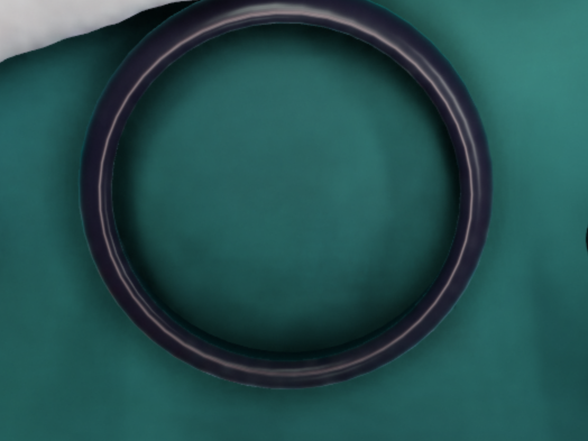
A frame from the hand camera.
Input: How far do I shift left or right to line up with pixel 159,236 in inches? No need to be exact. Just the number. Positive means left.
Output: 1
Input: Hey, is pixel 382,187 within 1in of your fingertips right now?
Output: No
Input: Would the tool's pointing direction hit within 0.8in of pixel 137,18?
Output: No
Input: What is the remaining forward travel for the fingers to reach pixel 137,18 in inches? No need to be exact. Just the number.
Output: 2
